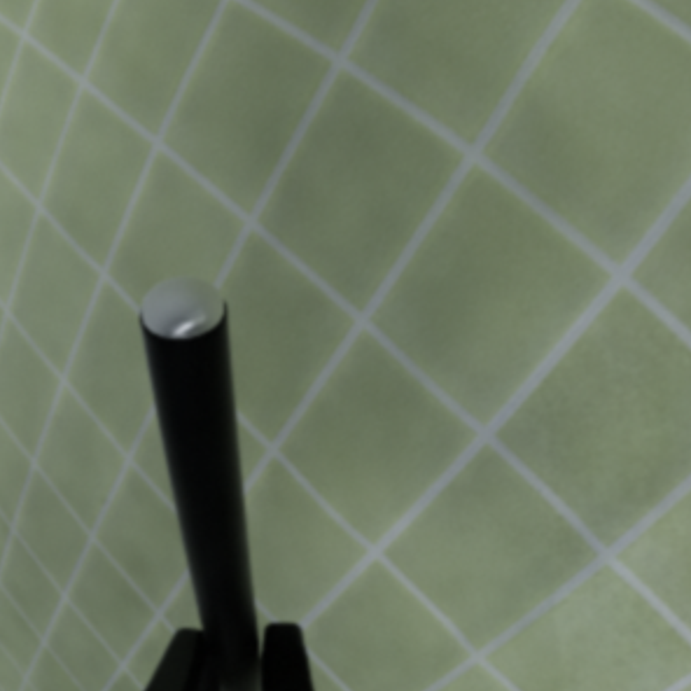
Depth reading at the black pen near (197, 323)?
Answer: 5.8 centimeters.
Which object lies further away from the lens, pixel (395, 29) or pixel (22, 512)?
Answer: Pixel (22, 512).
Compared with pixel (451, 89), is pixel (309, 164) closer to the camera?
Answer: No.
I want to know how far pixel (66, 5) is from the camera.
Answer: 19.4 centimeters.
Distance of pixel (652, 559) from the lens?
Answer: 14.0 centimeters.
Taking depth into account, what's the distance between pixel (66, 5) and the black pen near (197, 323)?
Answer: 18.9 centimeters.
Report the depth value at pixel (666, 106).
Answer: 12.1 centimeters.
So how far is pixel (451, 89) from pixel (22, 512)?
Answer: 23.9 centimeters.
